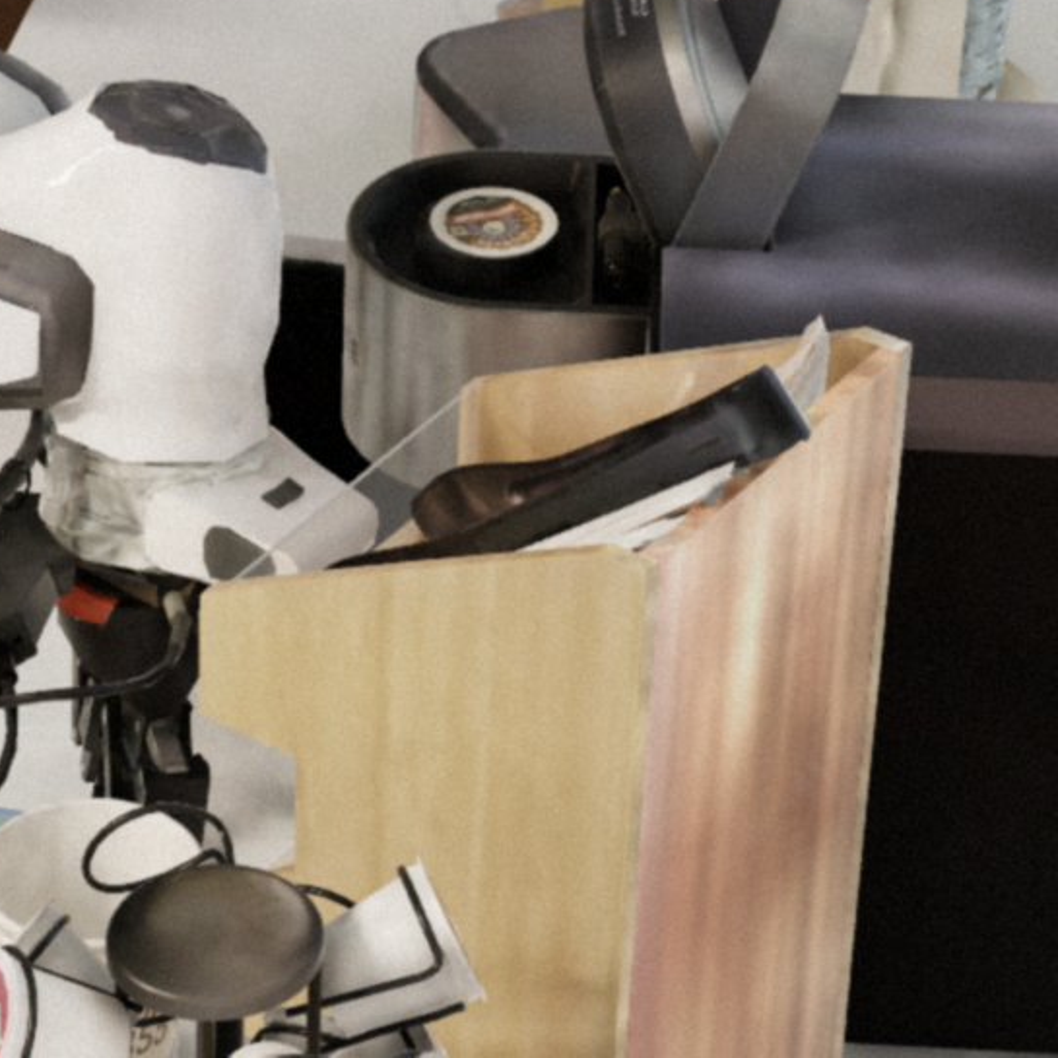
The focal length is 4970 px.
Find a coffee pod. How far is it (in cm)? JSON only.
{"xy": [482, 230], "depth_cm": 195.2}
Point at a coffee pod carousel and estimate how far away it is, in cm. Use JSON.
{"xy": [212, 919], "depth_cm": 153.2}
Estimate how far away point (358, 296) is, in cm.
194.3
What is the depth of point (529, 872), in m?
1.671
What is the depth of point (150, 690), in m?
1.952
